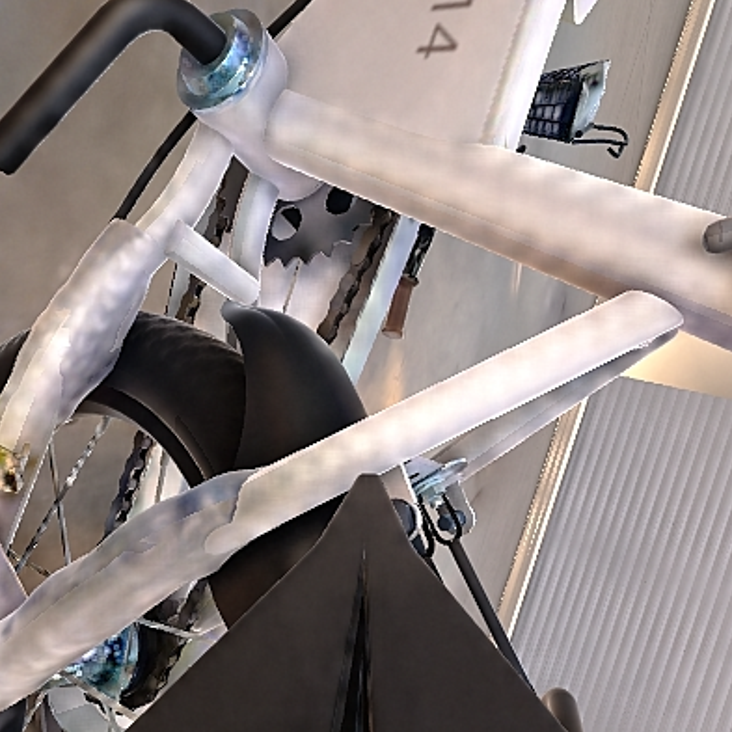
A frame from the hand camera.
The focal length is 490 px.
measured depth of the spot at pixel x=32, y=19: 12.9 in
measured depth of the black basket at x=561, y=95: 41.2 in
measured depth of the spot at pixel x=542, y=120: 43.0 in
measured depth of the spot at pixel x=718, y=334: 5.5 in
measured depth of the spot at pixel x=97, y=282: 7.7 in
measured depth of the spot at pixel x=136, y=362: 8.1 in
